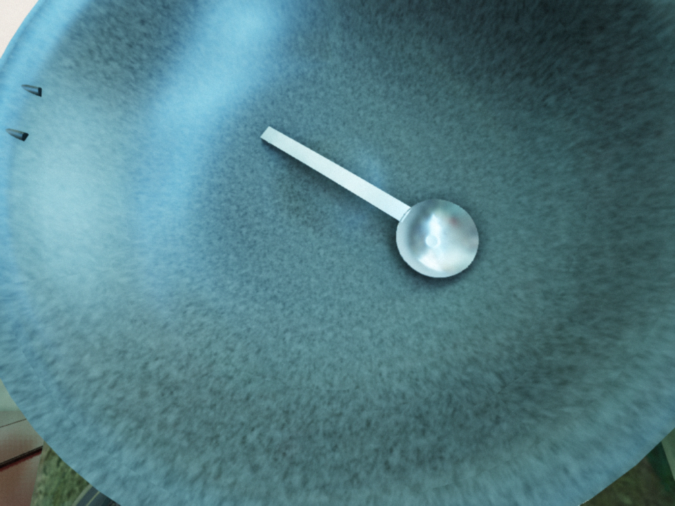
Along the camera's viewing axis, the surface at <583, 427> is 8.7 cm out.
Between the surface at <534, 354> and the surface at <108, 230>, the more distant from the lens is the surface at <108, 230>.
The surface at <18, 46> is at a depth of 13.4 cm.
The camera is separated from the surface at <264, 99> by 20.6 cm.
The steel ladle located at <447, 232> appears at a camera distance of 16.8 cm.
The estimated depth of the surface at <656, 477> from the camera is 18.5 cm.
